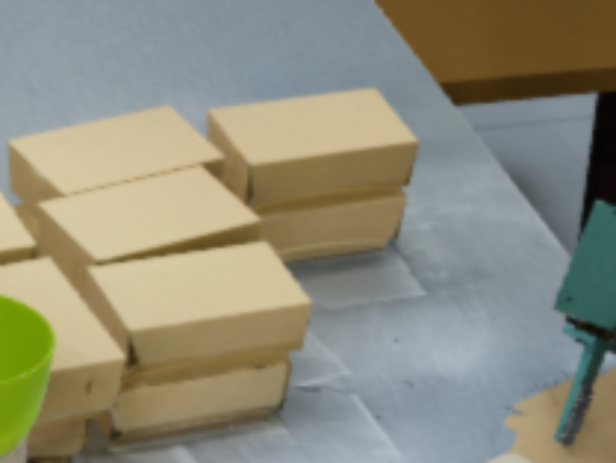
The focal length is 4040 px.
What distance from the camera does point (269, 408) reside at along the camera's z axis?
301.3cm

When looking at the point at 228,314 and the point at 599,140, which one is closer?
the point at 228,314

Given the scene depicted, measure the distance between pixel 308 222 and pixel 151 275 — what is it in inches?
9.83

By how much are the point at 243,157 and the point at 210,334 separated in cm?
23.7

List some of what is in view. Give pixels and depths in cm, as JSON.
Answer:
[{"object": "carton", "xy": [284, 237], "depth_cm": 320.0}]

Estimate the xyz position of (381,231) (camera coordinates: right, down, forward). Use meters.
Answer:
(0.059, 0.000, 3.234)

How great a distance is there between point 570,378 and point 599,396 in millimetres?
31

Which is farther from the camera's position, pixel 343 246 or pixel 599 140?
pixel 599 140

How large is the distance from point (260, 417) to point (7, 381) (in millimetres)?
362

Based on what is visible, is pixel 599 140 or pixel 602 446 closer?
pixel 602 446

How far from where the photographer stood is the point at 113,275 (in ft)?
9.77

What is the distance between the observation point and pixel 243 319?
2.95 m

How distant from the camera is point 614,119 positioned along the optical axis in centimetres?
452.5

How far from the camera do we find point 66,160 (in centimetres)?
311.7

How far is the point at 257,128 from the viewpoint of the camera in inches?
125.34

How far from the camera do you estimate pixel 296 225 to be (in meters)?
3.20

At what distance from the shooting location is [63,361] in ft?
9.43

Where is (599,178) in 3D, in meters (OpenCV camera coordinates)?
(0.326, -0.059, 4.561)
